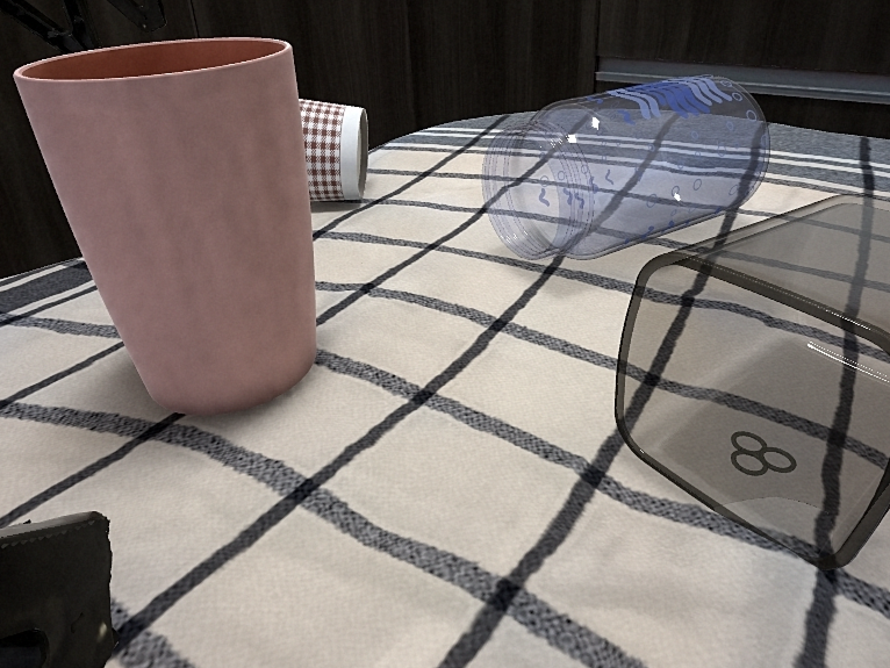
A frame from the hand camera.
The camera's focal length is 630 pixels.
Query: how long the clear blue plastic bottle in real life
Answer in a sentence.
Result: It measures roughly 129 mm.
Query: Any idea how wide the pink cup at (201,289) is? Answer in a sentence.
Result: I'd estimate 65 mm.
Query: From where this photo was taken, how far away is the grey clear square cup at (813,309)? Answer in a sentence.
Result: It's 126 mm away.
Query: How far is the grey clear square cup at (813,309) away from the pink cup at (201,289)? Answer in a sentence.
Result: They're about 149 mm apart.
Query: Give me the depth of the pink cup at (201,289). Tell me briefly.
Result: Maybe 176 mm.
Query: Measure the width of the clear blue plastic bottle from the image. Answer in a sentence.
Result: I'd put it at 66 mm.
